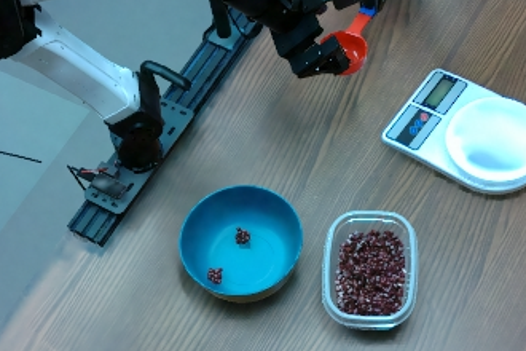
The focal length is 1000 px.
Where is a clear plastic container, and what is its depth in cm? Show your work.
Location: (399, 227)
Edge pixels: (370, 210), (370, 330)
Span in pixels = 330 − 210 = 120 px
Real span ≈ 16.6 cm
Distance from the camera = focal length × real span ÷ span in pixels = 1000 × 16.6 ÷ 120 = 138.3 cm
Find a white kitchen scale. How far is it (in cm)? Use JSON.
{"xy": [490, 158], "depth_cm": 140.3}
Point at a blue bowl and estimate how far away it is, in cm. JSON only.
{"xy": [274, 230], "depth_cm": 141.6}
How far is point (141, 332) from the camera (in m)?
1.37
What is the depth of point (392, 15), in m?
1.59
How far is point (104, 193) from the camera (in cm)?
144.0
